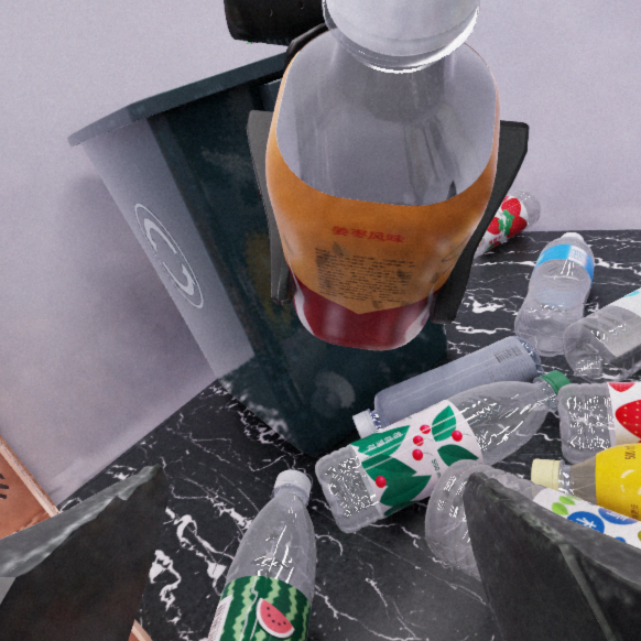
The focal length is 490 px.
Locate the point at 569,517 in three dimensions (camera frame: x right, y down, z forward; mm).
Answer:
(144, 114, 284)

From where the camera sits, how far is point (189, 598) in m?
0.404

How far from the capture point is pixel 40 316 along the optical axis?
1.839 ft

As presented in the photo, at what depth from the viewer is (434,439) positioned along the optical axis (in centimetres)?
38.9

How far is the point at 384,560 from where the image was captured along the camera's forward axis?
0.378m

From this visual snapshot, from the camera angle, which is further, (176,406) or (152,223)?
(176,406)

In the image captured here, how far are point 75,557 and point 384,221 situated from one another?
0.325 feet

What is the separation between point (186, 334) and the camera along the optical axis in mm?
697

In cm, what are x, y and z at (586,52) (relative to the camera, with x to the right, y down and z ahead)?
(37.5, -37.8, 69.0)

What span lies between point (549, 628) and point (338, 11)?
12.5cm

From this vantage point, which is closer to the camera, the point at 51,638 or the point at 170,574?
the point at 51,638

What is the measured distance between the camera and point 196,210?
14.35 inches

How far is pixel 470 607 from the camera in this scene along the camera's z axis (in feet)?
1.078

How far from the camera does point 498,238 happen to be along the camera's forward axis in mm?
764

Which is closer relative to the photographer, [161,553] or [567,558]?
[567,558]

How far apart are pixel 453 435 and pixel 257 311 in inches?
7.40

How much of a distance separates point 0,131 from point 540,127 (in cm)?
73.7
